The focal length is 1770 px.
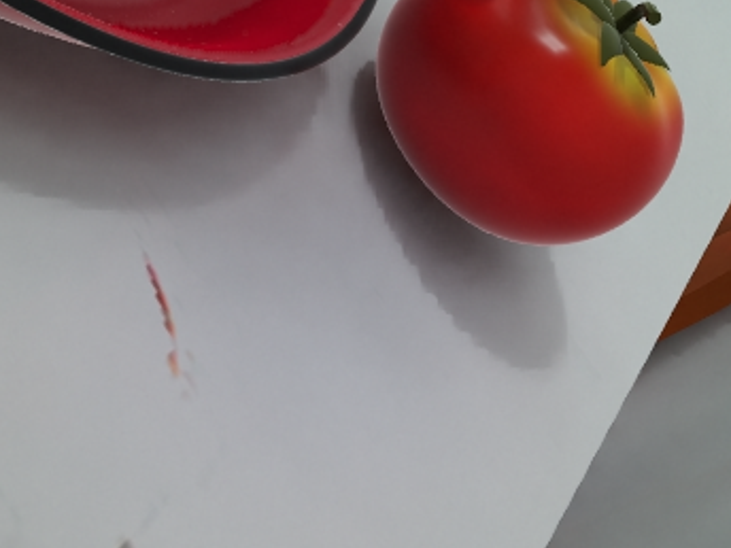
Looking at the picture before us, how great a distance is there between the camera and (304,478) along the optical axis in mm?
320

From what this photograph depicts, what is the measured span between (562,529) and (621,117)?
34.25 inches

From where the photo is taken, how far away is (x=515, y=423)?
1.299ft

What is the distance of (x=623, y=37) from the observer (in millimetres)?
399

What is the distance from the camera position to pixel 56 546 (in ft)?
0.852

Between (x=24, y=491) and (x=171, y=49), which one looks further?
(x=171, y=49)

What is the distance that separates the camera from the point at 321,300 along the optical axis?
0.354m

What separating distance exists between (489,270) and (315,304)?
0.269ft

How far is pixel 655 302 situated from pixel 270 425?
0.678 ft

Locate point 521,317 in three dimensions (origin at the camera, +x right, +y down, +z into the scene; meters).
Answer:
(0.037, 0.010, 0.424)

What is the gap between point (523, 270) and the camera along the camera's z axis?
1.437 ft

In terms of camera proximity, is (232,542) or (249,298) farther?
(249,298)

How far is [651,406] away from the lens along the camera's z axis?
1369mm

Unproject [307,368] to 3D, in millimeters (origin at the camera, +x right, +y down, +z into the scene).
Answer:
(-11, 18, 337)

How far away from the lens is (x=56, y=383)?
0.908 feet

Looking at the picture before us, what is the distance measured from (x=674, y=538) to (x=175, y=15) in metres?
0.793

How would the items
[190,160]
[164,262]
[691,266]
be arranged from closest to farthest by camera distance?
[164,262] < [190,160] < [691,266]
